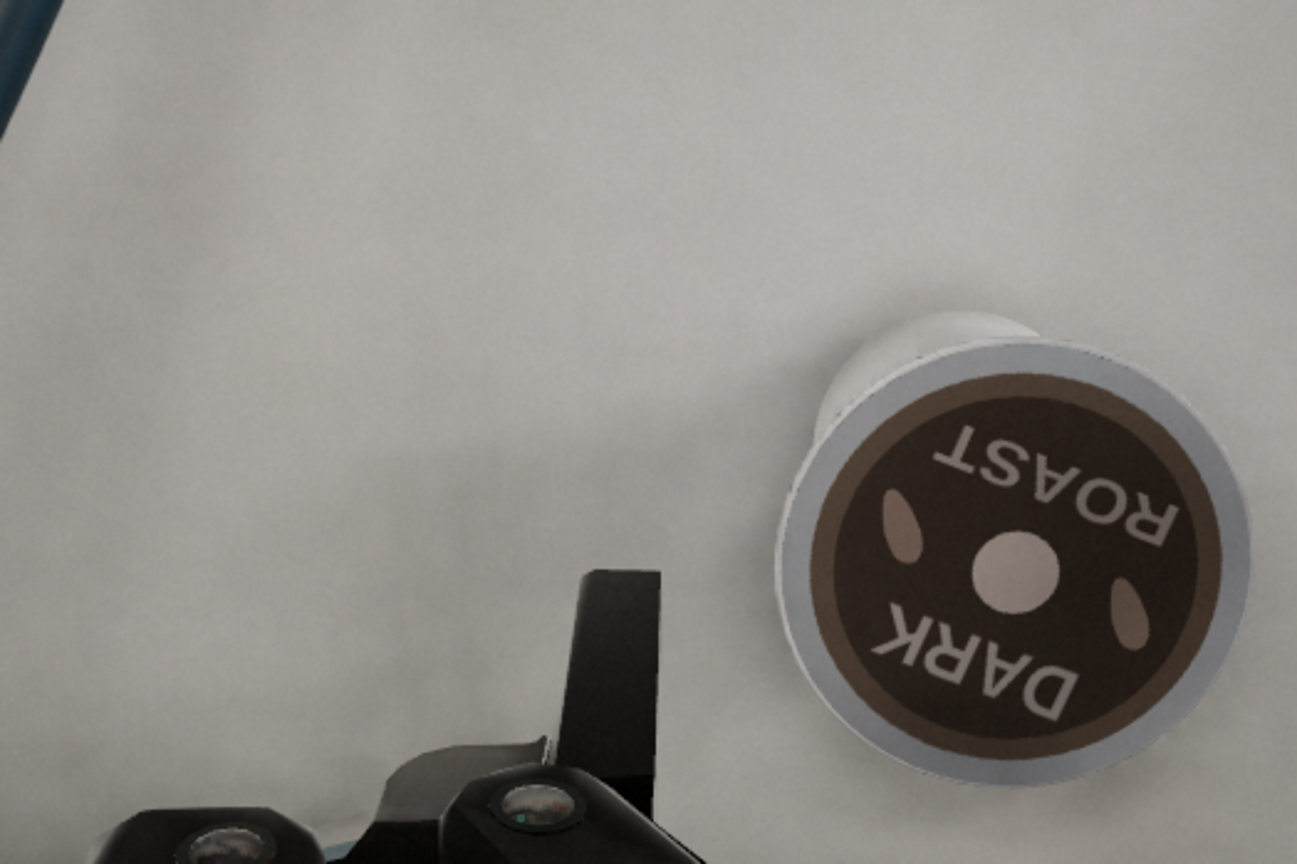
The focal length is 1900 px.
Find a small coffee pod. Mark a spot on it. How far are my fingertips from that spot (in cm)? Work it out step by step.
Where the fingertips would meet: pixel (1058, 660), depth ≈ 16.9 cm
Small coffee pod: pixel (1068, 511), depth ≈ 19.8 cm
Ahead = object depth - fingertip depth = 19.8 - 16.9 = 2.9 cm
Right of the fingertips ≈ 0.8 cm
Down from the fingertips ≈ -1.0 cm
Straight-line distance = √(ahead² + right² + down²) = √(2.9² + 0.8² + (-1.0)²) = 3.2 cm
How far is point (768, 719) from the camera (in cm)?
25.3
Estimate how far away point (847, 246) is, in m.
0.24
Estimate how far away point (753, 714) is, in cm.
25.3
